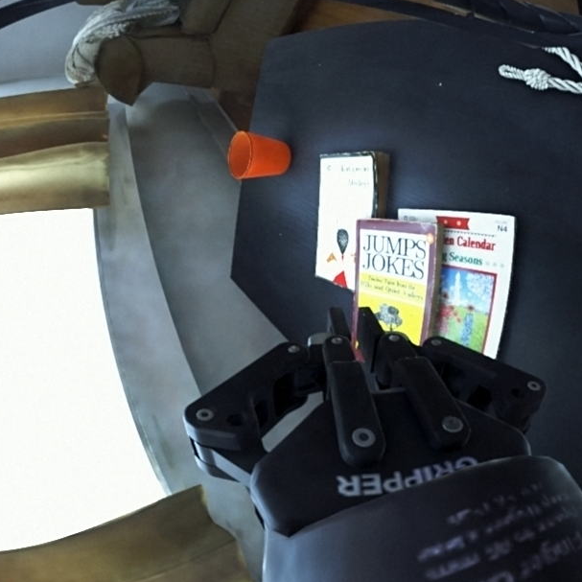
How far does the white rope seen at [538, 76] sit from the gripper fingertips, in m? 0.271 m.
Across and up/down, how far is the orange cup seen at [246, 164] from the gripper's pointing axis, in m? Left by 0.112 m, up by 0.114 m.
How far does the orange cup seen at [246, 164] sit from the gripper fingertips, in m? 0.394 m.
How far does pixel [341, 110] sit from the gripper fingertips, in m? 0.323 m.
